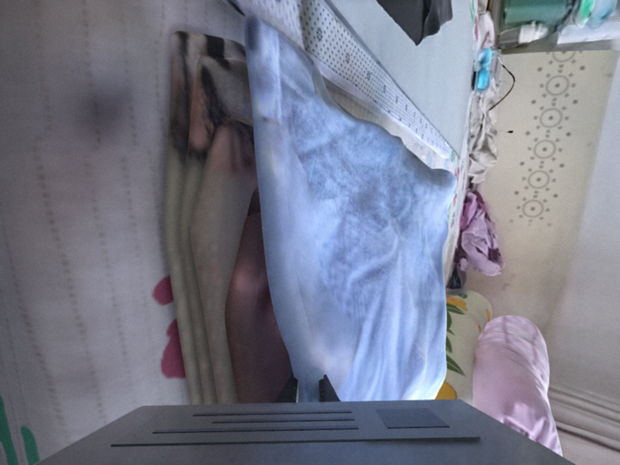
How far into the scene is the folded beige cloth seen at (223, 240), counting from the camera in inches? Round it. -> 6 inches
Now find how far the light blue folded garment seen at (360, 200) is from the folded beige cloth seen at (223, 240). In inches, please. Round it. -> 5 inches
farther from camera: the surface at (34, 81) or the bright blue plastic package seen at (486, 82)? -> the bright blue plastic package seen at (486, 82)
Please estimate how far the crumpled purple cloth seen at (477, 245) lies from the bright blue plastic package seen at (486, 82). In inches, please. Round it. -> 31 inches
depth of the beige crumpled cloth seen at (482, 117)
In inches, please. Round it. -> 57 inches
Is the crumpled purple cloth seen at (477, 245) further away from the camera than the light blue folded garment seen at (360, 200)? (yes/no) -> yes
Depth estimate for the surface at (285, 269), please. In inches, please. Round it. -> 6 inches
